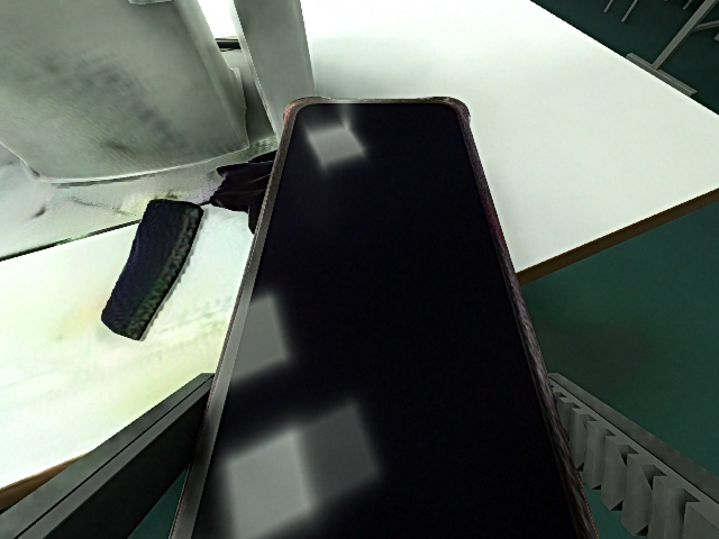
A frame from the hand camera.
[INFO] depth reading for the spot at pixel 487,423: 0.06 m
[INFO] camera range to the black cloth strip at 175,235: 0.15 m
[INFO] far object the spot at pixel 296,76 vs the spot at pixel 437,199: the spot at pixel 296,76
